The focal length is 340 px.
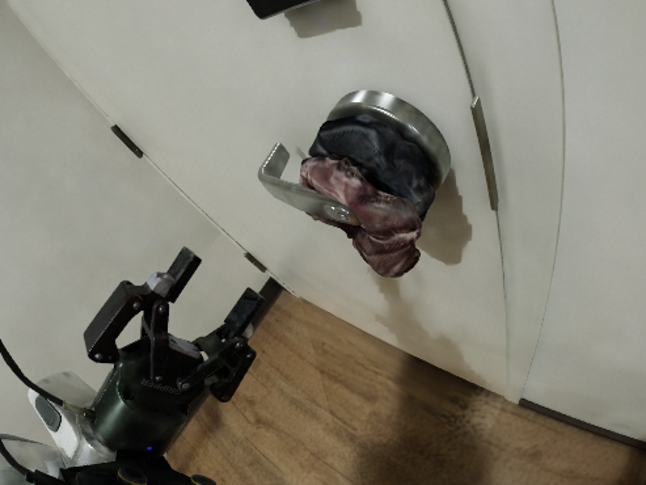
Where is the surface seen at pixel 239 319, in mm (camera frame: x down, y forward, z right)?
(64, 274, -69)

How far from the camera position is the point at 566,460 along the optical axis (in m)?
0.650

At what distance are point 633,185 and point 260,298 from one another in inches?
10.77

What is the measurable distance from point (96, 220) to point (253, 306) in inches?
35.02

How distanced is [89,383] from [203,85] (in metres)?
1.184

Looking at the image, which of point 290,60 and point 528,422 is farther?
point 528,422

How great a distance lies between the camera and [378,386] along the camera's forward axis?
1.076 meters

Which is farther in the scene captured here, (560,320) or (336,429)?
(336,429)

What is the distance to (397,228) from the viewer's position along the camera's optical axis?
181mm

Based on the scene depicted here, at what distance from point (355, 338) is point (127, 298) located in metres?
1.100

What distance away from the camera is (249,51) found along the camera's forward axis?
22.1cm

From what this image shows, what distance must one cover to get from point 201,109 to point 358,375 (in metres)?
1.021

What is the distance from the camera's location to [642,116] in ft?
0.332

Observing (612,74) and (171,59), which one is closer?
(612,74)

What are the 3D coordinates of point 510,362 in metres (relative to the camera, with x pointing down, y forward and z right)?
(0.212, 0.510, 0.322)

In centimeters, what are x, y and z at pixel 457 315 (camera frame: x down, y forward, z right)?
(10.6, 45.7, 19.1)

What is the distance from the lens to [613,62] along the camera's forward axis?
9.4 centimetres

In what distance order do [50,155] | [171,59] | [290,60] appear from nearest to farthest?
[290,60] → [171,59] → [50,155]

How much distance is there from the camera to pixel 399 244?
189mm

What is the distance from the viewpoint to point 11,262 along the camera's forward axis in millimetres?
710

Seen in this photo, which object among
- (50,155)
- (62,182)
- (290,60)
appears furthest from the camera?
(62,182)

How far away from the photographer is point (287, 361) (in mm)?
1297

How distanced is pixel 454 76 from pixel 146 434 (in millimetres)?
304
